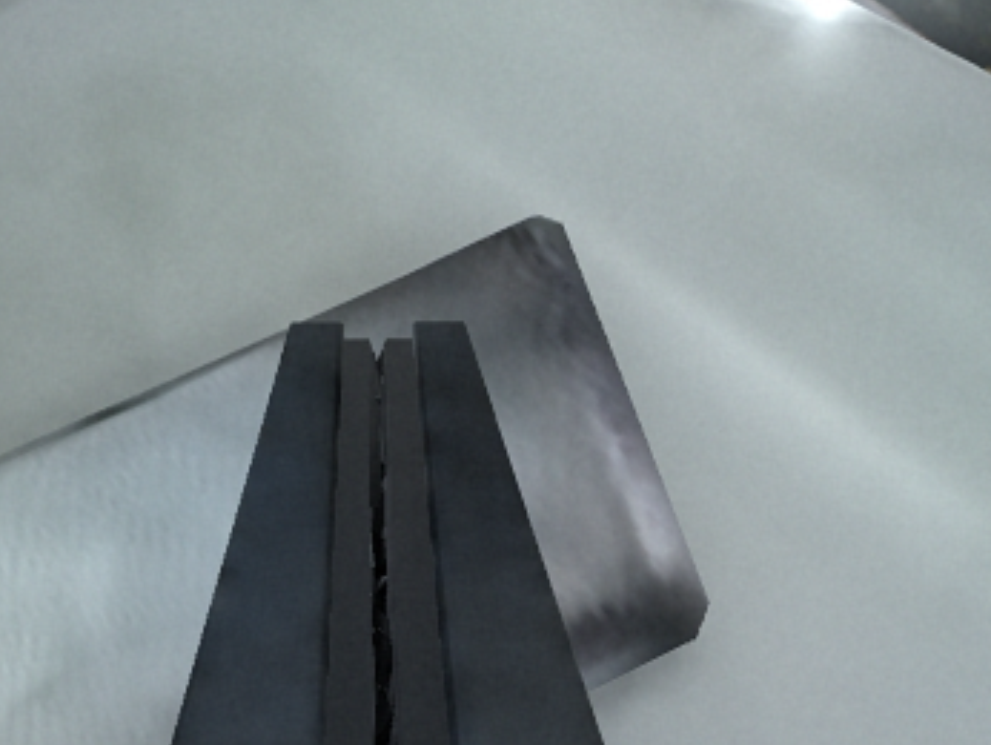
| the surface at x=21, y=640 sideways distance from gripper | Left by 2.4 in. |
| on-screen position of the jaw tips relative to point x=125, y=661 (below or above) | Above. |
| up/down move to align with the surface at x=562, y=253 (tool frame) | Down by 0.9 in. |
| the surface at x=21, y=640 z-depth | 7.3 in. |
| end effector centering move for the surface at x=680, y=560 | Right by 2.0 in, down by 2.4 in. |
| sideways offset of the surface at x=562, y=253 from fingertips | Right by 1.3 in. |
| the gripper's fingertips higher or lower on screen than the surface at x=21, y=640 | Higher. |
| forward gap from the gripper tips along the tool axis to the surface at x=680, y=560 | 2.8 in. |
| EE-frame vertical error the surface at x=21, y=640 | Down by 3.2 in. |
